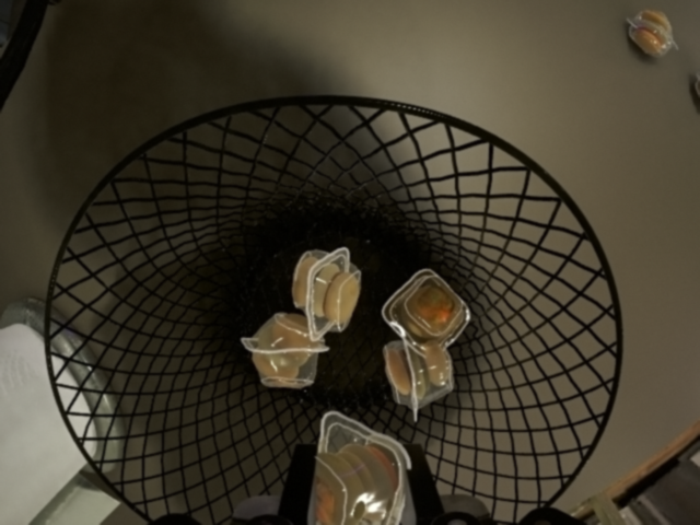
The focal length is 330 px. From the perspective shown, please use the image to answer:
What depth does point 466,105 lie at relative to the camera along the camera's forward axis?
6.64 inches

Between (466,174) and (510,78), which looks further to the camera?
(510,78)

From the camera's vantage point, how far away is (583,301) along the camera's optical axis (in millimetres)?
184

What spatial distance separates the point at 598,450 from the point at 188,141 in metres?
0.35

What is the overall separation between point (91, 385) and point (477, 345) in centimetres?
27.7

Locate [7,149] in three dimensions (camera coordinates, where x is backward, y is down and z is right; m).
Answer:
(-0.175, -0.102, -0.310)

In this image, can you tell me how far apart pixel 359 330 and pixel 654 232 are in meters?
0.23

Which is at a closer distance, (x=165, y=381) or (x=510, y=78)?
(x=510, y=78)

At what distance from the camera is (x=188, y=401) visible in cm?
20.1

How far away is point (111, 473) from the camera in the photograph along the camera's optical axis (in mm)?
220

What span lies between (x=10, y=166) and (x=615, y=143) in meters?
0.48

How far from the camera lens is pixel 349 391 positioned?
0.20m

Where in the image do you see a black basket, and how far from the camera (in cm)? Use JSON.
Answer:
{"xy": [471, 129], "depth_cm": 6.8}

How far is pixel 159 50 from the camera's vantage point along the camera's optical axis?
0.542ft

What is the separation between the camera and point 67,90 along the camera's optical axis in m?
0.17

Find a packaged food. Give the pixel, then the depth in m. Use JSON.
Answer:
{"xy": [287, 339], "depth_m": 0.153}

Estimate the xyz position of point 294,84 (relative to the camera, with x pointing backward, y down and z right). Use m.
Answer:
(-0.169, -0.100, -0.031)

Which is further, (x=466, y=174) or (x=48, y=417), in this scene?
(x=48, y=417)

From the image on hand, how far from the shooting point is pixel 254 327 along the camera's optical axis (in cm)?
19.1
